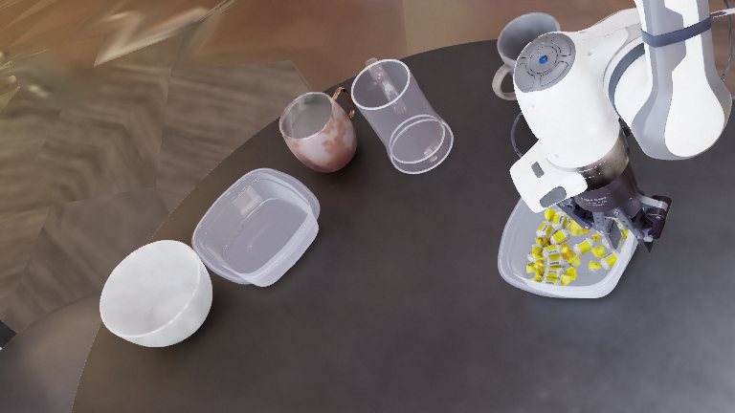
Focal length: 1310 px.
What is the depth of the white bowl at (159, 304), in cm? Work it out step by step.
Real size ≈ 15.6 cm
Edges: (118, 336), (198, 256)
Apparent size = √((198 − 118)² + (336 − 256)²) = 113 px
Distance from the camera = focal length × real size / apparent size = 1310 × 15.6 / 113 = 180.8 cm
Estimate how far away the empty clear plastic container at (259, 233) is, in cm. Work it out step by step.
Real size ≈ 17.6 cm
Edges: (214, 272), (303, 184)
Apparent size = √((303 − 214)² + (272 − 184)²) = 125 px
Distance from the camera = focal length × real size / apparent size = 1310 × 17.6 / 125 = 184.4 cm
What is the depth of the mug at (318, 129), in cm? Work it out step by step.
Real size ≈ 11.8 cm
Edges: (312, 91), (325, 171)
Apparent size = √((325 − 312)² + (171 − 91)²) = 81 px
Distance from the camera = focal length × real size / apparent size = 1310 × 11.8 / 81 = 190.8 cm
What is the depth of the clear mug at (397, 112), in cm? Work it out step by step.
Real size ≈ 17.1 cm
Edges: (366, 67), (435, 166)
Apparent size = √((435 − 366)² + (166 − 67)²) = 121 px
Distance from the camera = focal length × real size / apparent size = 1310 × 17.1 / 121 = 185.1 cm
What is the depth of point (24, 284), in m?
3.195
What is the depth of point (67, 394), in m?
2.287
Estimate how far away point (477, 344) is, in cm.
165.6
